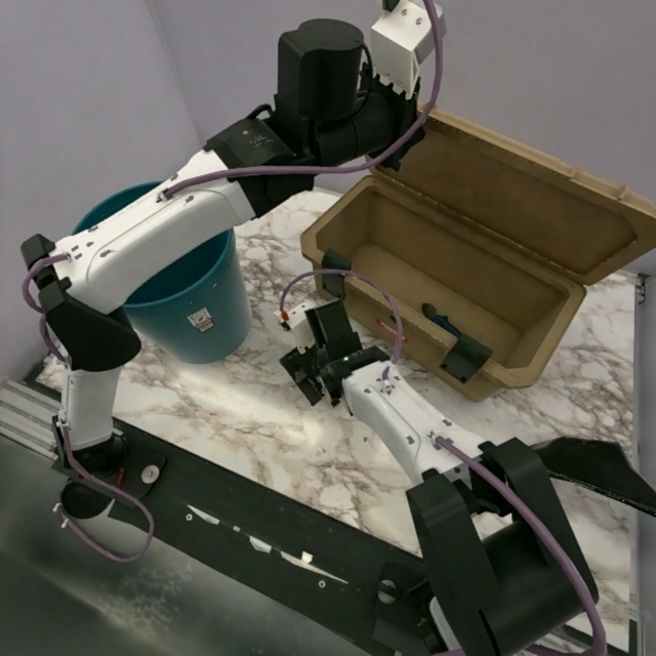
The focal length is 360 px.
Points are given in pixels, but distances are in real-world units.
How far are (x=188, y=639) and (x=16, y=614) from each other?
10.62 inches

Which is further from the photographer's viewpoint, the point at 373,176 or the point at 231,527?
the point at 373,176

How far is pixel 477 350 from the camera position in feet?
1.713

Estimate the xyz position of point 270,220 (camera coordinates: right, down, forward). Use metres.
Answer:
(-0.148, -0.274, 0.913)

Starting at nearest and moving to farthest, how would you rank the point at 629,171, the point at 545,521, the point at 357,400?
1. the point at 545,521
2. the point at 357,400
3. the point at 629,171

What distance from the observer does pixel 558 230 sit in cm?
52.2

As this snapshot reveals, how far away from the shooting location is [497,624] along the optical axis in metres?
0.219

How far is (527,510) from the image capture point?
21.5cm

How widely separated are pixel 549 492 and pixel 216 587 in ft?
1.781

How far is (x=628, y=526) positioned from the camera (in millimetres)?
588

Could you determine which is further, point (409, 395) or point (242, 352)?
point (242, 352)

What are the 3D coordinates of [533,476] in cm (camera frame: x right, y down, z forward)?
(13.5, 9.7, 23.4)

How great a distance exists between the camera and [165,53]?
83.3cm

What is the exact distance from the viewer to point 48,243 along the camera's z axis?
0.329 meters

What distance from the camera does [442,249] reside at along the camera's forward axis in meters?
0.736

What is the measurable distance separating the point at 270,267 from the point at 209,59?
47.7 cm

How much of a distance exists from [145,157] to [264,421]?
2.295ft
